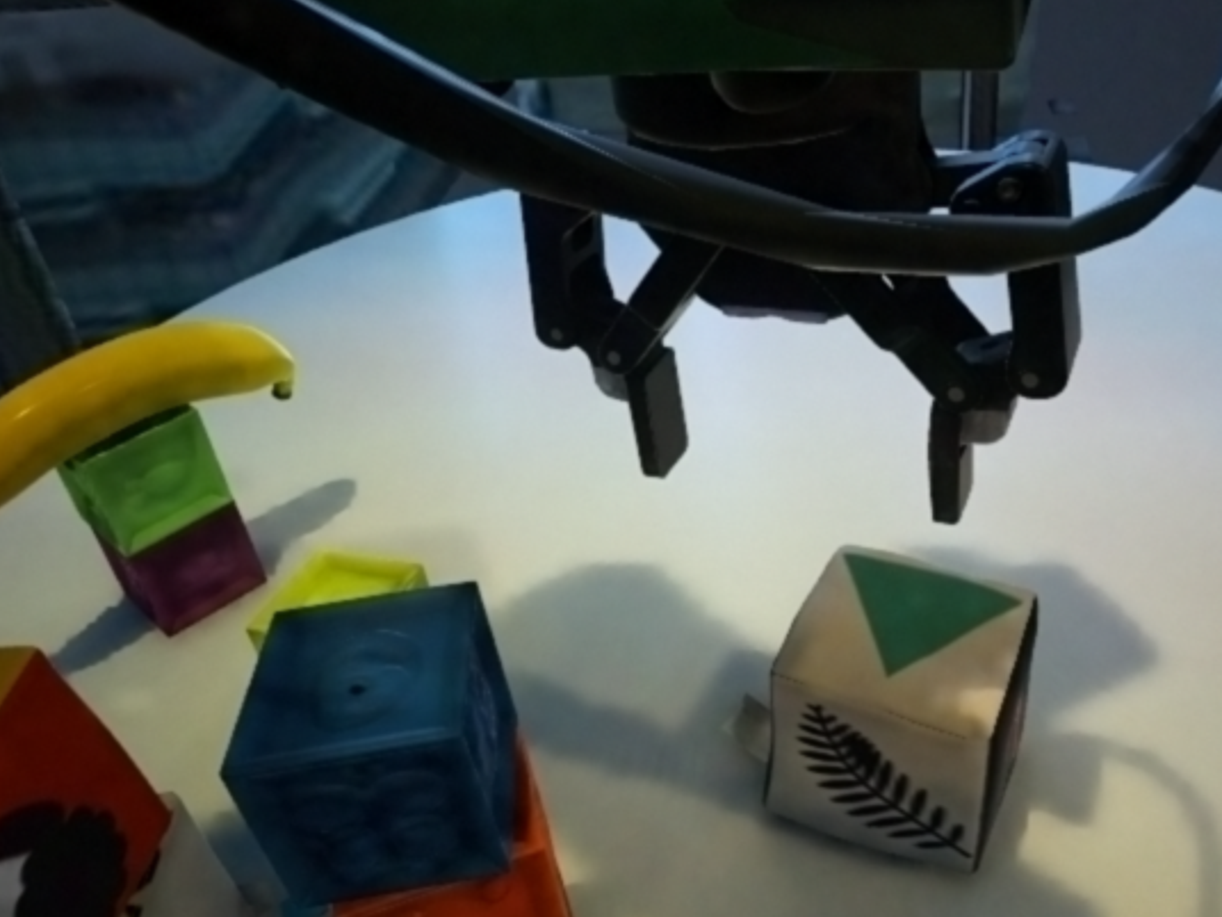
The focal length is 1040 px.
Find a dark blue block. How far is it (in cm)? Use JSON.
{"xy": [327, 728], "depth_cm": 24.5}
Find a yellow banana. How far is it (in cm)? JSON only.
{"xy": [185, 361], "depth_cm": 47.6}
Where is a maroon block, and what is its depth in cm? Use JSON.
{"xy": [194, 589], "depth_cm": 51.8}
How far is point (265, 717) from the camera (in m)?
0.249
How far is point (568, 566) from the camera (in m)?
0.534
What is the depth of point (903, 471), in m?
0.578
